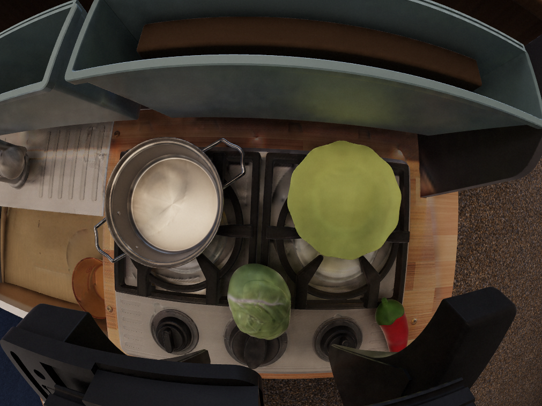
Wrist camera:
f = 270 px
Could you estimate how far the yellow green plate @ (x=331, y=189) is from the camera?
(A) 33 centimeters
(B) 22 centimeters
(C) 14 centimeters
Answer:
(B) 22 centimeters
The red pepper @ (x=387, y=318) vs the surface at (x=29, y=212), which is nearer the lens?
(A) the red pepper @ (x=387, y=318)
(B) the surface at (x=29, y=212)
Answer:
(A) the red pepper @ (x=387, y=318)
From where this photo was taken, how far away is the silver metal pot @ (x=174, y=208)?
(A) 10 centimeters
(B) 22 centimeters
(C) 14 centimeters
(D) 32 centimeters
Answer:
(B) 22 centimeters
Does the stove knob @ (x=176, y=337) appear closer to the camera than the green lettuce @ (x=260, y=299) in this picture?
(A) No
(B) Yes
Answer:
(A) No
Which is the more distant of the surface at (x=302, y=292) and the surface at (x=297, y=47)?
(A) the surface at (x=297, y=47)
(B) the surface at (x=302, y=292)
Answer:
(B) the surface at (x=302, y=292)
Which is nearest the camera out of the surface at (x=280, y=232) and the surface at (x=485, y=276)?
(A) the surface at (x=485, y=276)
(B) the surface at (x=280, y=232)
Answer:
(B) the surface at (x=280, y=232)
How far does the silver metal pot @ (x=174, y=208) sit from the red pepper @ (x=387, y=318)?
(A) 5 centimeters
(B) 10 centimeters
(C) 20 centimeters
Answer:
(C) 20 centimeters
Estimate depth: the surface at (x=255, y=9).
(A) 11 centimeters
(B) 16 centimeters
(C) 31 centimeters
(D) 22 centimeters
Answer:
(A) 11 centimeters
